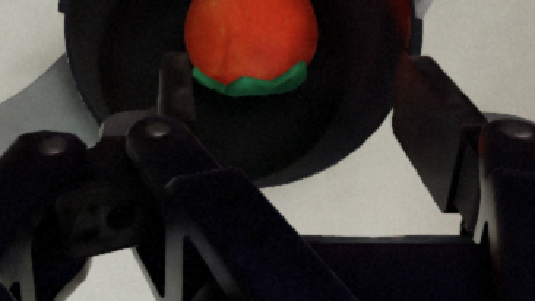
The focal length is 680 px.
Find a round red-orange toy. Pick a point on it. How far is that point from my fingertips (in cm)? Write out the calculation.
Where the fingertips would meet: at (289, 83), depth ≈ 17.4 cm
Round red-orange toy: at (250, 54), depth ≈ 25.3 cm
Ahead = object depth − fingertip depth = 25.3 − 17.4 = 7.9 cm
Right of the fingertips ≈ -0.1 cm
Down from the fingertips ≈ -0.8 cm
Distance = √(ahead² + right² + down²) = √(7.9² + (-0.1)² + (-0.8)²) = 7.9 cm
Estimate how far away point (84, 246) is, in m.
0.123
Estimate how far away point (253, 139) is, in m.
0.297
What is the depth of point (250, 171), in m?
0.292
